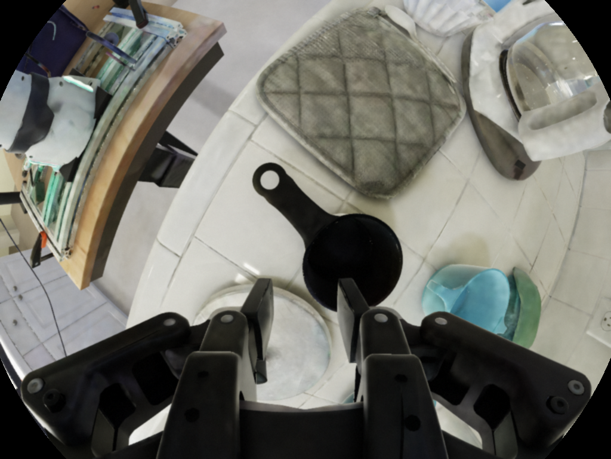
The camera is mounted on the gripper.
Which is at less depth: pixel (110, 198) or the spoon near (397, 16)? Use a full sentence.
Between pixel (110, 198) and the spoon near (397, 16), the one that comes first in depth is the spoon near (397, 16).
How far apart, point to point, are the grey pot holder near (377, 131) and the spoon near (397, 16)? Use a full sentence.
Taking depth into account, the grey pot holder near (377, 131) and the spoon near (397, 16) are 0.177 m apart.
Would you say the black measuring cup near (378, 256) lies more than 0.08 m from where the camera is? Answer yes or no.
yes
the depth at the grey pot holder near (377, 131)? Use a full sentence.
The distance from the camera to the grey pot holder near (377, 131) is 0.199 m.
Order pixel (358, 24) and pixel (142, 36) by distance to the camera: which is closest? Use a full sentence.
Out of pixel (358, 24) and pixel (142, 36), closest to the camera is pixel (358, 24).
